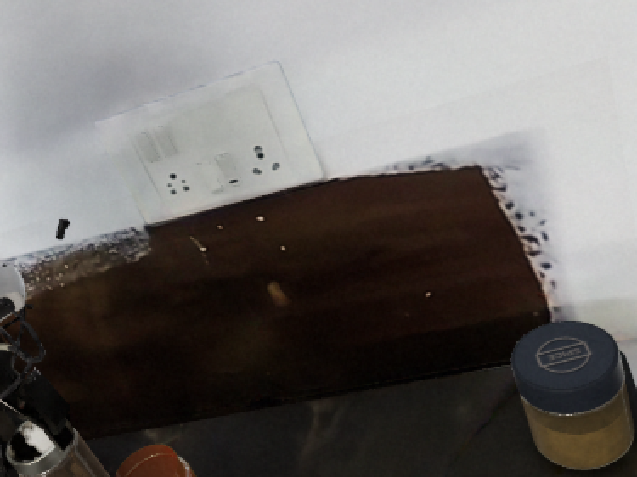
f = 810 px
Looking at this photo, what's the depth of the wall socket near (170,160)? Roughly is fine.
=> 37 inches
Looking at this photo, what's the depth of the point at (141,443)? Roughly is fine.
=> 39 inches
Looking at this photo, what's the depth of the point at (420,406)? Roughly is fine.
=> 35 inches
